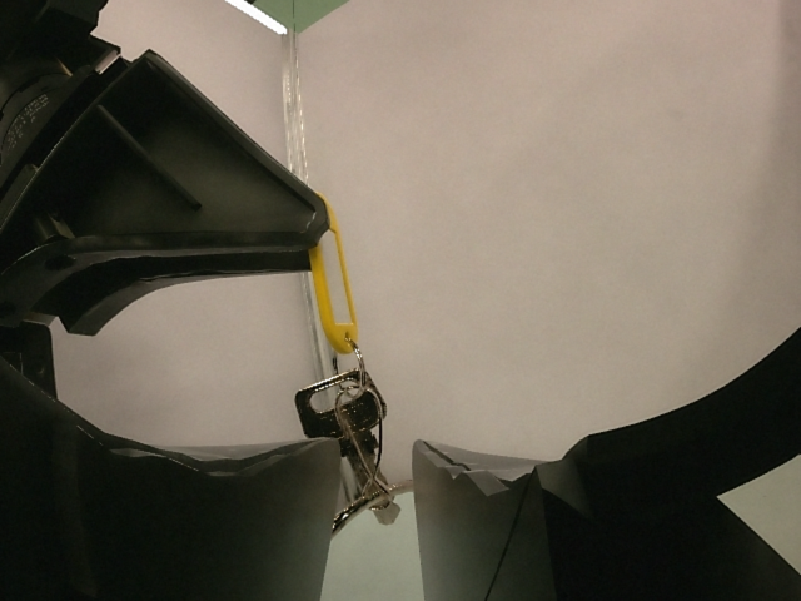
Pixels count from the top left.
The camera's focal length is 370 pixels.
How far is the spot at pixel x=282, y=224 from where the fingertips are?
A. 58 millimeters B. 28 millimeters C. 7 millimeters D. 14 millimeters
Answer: A.
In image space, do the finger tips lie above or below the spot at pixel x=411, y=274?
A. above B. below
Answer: B.
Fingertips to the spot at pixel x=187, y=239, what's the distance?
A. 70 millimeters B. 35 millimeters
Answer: A.
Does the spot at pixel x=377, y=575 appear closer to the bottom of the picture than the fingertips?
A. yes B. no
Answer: A.
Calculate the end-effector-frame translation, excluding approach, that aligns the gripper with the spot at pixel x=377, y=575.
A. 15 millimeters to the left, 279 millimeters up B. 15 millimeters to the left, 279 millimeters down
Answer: B.
